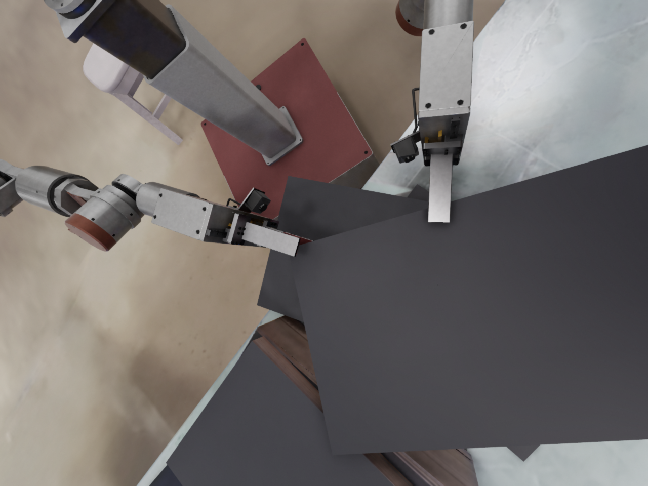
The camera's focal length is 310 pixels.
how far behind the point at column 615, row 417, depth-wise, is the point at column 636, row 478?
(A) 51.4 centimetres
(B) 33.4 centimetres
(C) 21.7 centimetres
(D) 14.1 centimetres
D
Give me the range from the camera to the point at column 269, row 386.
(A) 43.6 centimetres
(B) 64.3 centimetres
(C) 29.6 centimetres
A
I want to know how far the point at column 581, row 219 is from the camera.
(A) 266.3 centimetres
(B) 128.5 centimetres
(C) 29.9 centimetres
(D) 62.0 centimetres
C
